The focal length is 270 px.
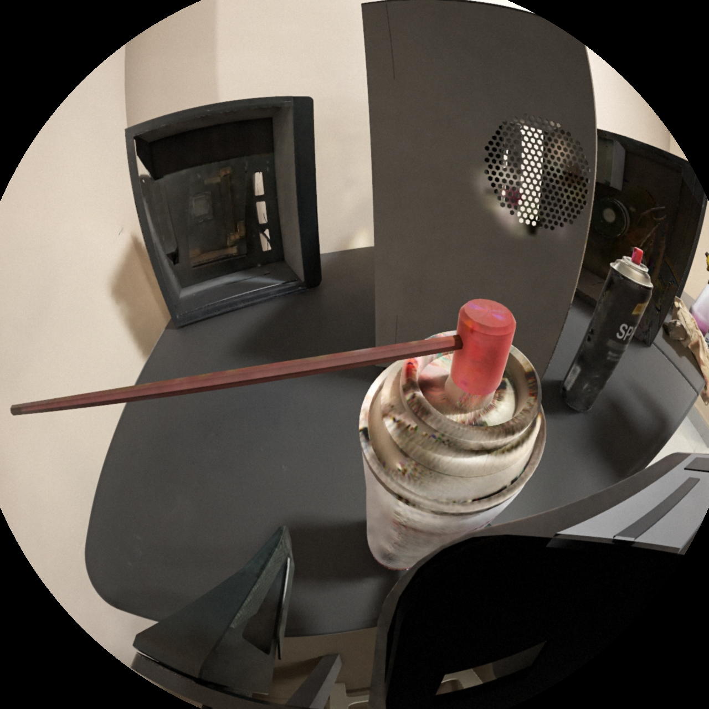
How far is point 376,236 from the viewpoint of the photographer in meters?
0.20

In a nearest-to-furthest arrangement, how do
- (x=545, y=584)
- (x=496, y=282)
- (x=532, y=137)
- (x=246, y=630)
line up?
(x=545, y=584) → (x=246, y=630) → (x=532, y=137) → (x=496, y=282)

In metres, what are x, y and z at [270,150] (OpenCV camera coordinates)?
(-0.169, -0.410, 0.407)

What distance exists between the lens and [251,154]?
0.40 meters

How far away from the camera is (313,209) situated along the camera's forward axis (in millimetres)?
392

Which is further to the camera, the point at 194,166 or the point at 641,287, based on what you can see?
the point at 194,166

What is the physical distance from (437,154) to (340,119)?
1.756ft

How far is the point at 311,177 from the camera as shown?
0.35 metres

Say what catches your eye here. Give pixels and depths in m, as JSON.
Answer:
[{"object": "black spray can", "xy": [625, 306], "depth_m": 0.145}, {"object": "grey pc case", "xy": [428, 203], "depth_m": 0.171}, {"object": "black open pc case", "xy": [209, 174], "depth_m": 0.373}]

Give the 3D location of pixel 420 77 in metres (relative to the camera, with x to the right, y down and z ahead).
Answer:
(0.046, -0.196, 0.110)

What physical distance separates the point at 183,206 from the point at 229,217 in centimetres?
10.4

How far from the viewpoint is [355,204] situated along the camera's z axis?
616mm

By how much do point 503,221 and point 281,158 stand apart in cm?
41.8

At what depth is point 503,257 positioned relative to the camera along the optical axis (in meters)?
0.17

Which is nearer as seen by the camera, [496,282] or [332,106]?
[496,282]

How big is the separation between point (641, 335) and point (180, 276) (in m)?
0.94

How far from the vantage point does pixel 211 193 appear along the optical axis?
0.40 m

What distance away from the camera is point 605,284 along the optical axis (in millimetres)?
169
